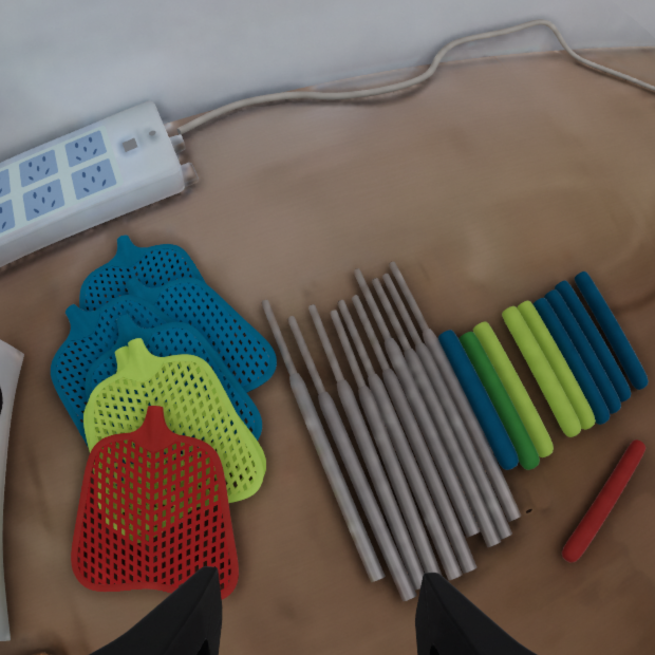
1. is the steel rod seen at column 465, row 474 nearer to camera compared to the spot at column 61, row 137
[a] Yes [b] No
a
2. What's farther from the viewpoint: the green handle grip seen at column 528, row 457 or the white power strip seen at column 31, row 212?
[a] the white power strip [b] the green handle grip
a
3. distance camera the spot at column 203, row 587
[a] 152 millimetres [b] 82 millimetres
b
